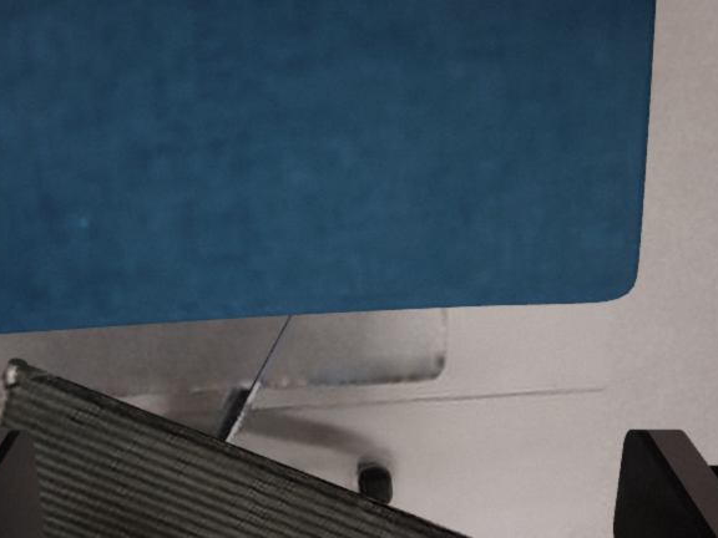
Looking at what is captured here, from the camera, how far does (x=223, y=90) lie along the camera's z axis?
0.416m

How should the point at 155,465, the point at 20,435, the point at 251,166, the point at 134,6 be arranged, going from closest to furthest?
the point at 20,435, the point at 134,6, the point at 251,166, the point at 155,465

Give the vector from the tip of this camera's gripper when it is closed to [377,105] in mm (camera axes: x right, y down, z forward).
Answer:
(13, -106, 284)

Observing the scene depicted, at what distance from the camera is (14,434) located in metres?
0.123

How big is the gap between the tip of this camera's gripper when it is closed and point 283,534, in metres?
0.722

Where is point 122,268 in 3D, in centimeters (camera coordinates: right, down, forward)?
(-11.7, 0.0, 44.4)

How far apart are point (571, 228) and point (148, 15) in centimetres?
22.4

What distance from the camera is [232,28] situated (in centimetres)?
40.7

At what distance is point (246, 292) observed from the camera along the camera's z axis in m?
0.451

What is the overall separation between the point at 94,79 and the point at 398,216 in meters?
0.157

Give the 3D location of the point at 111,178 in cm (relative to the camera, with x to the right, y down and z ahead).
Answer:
(-11.9, -4.3, 42.8)

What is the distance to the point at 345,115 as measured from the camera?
1.387ft

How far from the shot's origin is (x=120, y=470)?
795 mm

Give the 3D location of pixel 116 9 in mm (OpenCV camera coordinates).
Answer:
(-109, -117, 402)

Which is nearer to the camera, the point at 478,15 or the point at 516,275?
the point at 478,15

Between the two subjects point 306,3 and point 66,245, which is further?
point 66,245

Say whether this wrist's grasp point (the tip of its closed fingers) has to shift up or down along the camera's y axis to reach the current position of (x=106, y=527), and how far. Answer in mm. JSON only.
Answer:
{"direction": "down", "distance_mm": 206}

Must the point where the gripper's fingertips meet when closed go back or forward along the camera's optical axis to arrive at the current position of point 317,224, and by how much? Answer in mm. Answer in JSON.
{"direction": "forward", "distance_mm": 302}

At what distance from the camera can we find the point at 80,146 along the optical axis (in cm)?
42.2

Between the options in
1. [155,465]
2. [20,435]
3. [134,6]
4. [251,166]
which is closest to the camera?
[20,435]

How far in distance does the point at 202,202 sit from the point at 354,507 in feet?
1.518

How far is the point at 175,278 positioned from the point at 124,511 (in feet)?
1.440

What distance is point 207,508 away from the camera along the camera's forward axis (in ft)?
2.665

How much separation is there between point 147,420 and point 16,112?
1.374 feet

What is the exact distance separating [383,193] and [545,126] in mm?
82

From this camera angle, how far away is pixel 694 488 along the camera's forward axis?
114 mm
